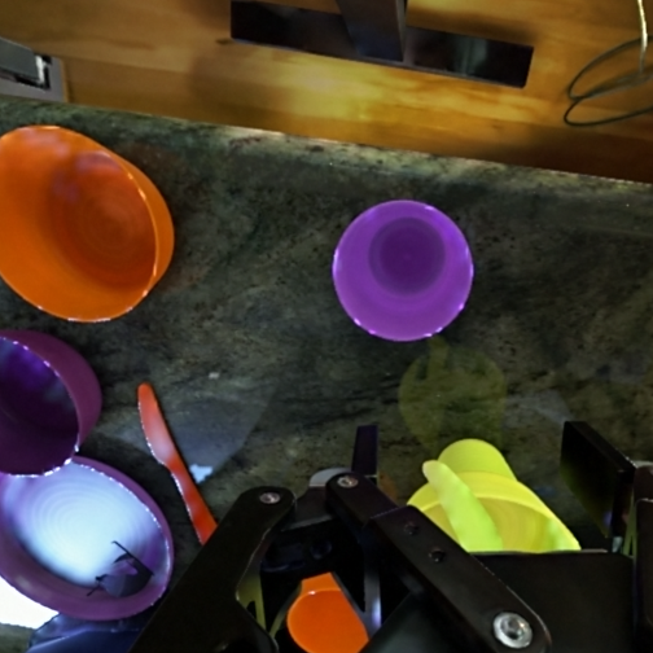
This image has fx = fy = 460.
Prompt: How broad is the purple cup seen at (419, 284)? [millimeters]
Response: 78 millimeters, roughly.

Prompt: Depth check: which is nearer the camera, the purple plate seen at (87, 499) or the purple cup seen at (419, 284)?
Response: Should be the purple cup.

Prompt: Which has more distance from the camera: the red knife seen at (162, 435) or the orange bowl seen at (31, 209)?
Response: My answer is the red knife.

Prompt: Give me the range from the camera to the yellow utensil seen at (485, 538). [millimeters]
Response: The camera is 254 millimeters from the yellow utensil seen at (485, 538).

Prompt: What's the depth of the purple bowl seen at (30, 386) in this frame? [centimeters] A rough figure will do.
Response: 39 centimeters from the camera.

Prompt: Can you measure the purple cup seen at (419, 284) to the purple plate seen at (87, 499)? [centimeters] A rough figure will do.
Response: I'd say 36 centimeters.

